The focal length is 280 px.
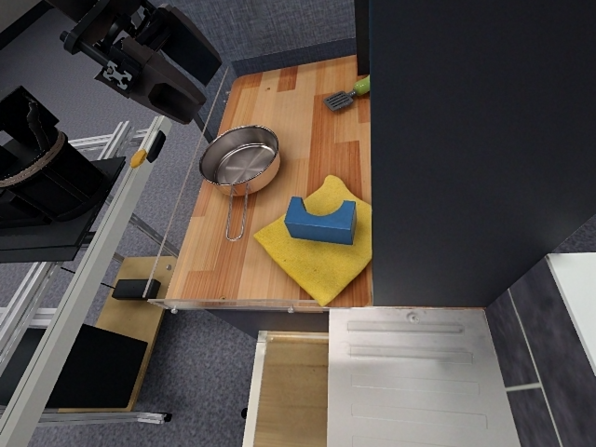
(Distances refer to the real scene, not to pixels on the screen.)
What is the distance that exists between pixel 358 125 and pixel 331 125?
1.34 inches

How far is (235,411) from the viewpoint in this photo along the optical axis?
2.480 ft

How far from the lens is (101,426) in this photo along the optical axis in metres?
0.81

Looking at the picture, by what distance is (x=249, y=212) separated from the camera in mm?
324

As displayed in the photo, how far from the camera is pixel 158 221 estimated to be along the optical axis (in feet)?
3.92

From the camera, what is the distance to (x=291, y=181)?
33.6 cm

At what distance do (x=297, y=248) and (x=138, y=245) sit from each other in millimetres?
1085

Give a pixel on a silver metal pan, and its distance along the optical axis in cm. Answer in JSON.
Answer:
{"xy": [234, 157], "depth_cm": 37.8}

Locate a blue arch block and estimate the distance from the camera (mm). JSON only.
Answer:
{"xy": [331, 230], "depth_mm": 250}

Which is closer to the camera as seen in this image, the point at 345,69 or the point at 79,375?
the point at 345,69

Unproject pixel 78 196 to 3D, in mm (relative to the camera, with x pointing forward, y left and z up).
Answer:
(357, 275, 34)

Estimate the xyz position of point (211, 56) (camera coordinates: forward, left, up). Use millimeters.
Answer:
(207, 63, 122)

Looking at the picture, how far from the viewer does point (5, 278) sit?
47.68 inches

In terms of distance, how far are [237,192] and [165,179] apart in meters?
1.16

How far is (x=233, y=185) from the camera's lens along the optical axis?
12.53 inches

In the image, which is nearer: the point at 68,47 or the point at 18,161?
the point at 68,47

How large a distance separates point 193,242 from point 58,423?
21.33 inches

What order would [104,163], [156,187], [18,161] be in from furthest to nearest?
[156,187] > [104,163] > [18,161]

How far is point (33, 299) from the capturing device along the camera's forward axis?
13.37 inches
